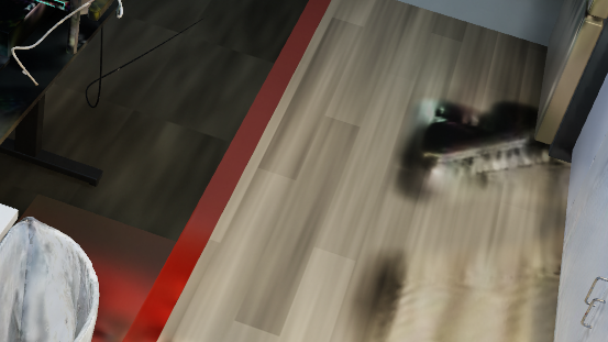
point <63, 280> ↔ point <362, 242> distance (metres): 1.45
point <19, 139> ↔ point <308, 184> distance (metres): 1.07
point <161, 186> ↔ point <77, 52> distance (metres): 0.89
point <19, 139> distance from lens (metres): 3.75
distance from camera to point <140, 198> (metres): 3.81
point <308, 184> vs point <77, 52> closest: point <77, 52>
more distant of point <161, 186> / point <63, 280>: point <161, 186>
